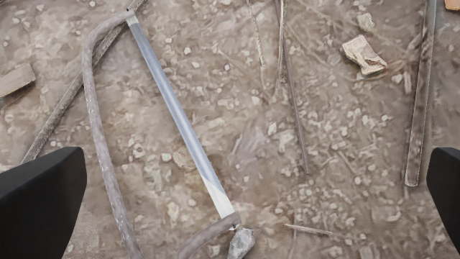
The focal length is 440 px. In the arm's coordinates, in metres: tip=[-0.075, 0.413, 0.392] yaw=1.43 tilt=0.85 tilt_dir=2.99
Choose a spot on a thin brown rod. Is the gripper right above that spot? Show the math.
Thin brown rod: at (295, 109)
Going straight down, the gripper lands: below the image
Offset right in the image ≈ 0.073 m
Offset up in the image ≈ 0.185 m
Image right, in the arm's axes = (cos(yaw), sin(yaw)) = (cos(1.43), sin(1.43)) = (0.140, 0.990)
Image up, in the arm's axes = (-sin(yaw), cos(yaw)) = (-0.990, 0.140)
Move = offset right * image right + offset up * image up = 0.073 * (0.140, 0.990) + 0.185 * (-0.990, 0.140) = (-0.173, 0.098) m
Target = tip + move = (-0.075, 0.413) + (-0.173, 0.098) = (-0.248, 0.511) m
Length of the move = sqrt((-0.173)^2 + 0.098^2) = 0.199 m
Lined up (within 0.02 m)? 0.199 >= 0.02, so no
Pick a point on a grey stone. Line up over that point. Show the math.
Grey stone: at (240, 241)
Going straight down, the gripper lands: below the image
Offset right in the image ≈ 0.010 m
Offset up in the image ≈ 0.043 m
Image right, in the arm's axes = (cos(yaw), sin(yaw)) = (cos(1.43), sin(1.43)) = (0.140, 0.990)
Image up, in the arm's axes = (-sin(yaw), cos(yaw)) = (-0.990, 0.140)
Move = offset right * image right + offset up * image up = 0.010 * (0.140, 0.990) + 0.043 * (-0.990, 0.140) = (-0.041, 0.016) m
Target = tip + move = (-0.075, 0.413) + (-0.041, 0.016) = (-0.116, 0.429) m
Length of the move = sqrt((-0.041)^2 + 0.016^2) = 0.044 m
Lined up already (within 0.02 m)? 0.044 >= 0.02, so no
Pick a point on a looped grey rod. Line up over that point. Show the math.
Looped grey rod: at (224, 225)
Going straight down, the gripper lands: below the image
Offset right in the image ≈ -0.005 m
Offset up in the image ≈ 0.043 m
Image right, in the arm's axes = (cos(yaw), sin(yaw)) = (cos(1.43), sin(1.43)) = (0.140, 0.990)
Image up, in the arm's axes = (-sin(yaw), cos(yaw)) = (-0.990, 0.140)
Move = offset right * image right + offset up * image up = -0.005 * (0.140, 0.990) + 0.043 * (-0.990, 0.140) = (-0.043, 0.001) m
Target = tip + move = (-0.075, 0.413) + (-0.043, 0.001) = (-0.118, 0.414) m
Length of the move = sqrt((-0.043)^2 + 0.001^2) = 0.043 m
Lined up already (within 0.02 m)? 0.043 >= 0.02, so no
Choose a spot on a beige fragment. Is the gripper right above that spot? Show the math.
Beige fragment: at (358, 54)
Going straight down, the gripper lands: below the image
Offset right in the image ≈ 0.150 m
Offset up in the image ≈ 0.259 m
Image right, in the arm's axes = (cos(yaw), sin(yaw)) = (cos(1.43), sin(1.43)) = (0.140, 0.990)
Image up, in the arm's axes = (-sin(yaw), cos(yaw)) = (-0.990, 0.140)
Move = offset right * image right + offset up * image up = 0.150 * (0.140, 0.990) + 0.259 * (-0.990, 0.140) = (-0.235, 0.185) m
Target = tip + move = (-0.075, 0.413) + (-0.235, 0.185) = (-0.310, 0.598) m
Length of the move = sqrt((-0.235)^2 + 0.185^2) = 0.299 m
Lined up (within 0.02 m)? 0.299 >= 0.02, so no
